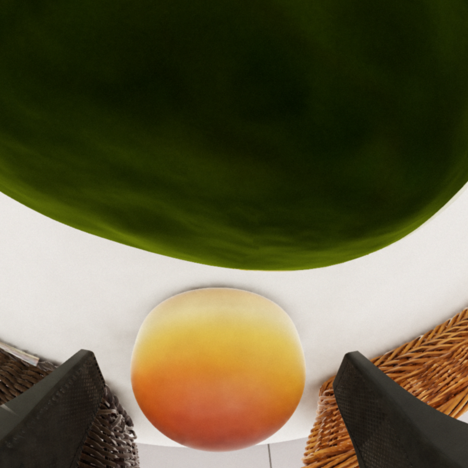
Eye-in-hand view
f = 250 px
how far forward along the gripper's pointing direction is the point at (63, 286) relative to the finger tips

Roughly 2.1 cm ahead of the tips.

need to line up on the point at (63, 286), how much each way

7.1 cm to the left and 2.7 cm up in the tool frame.

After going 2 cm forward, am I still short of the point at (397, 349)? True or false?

true

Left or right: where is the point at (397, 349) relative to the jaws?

Right, I think.

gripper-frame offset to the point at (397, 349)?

Using the gripper's own axes, the move from the fingertips to the point at (397, 349) is 12.2 cm to the right, 3.8 cm down and 3.6 cm forward.

